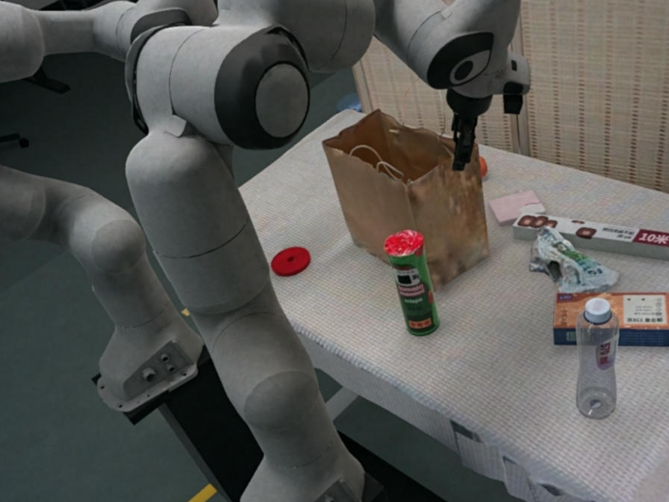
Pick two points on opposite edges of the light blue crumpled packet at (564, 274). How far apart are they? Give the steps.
Physical size ≈ 8.8 cm
Edge pixels: (556, 287), (580, 252)
Size in the image = √((580 − 556)² + (287 − 252)²) = 42 px
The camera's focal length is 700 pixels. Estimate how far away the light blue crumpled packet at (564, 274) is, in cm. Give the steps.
Depth = focal length × physical size / size in the image = 700 × 8.8 / 42 = 146.7 cm
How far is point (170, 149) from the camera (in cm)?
67.5
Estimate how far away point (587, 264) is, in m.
1.354
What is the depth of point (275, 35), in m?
0.665
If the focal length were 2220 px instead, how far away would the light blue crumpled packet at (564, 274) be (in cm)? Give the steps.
Depth = focal length × physical size / size in the image = 2220 × 8.8 / 42 = 465.1 cm
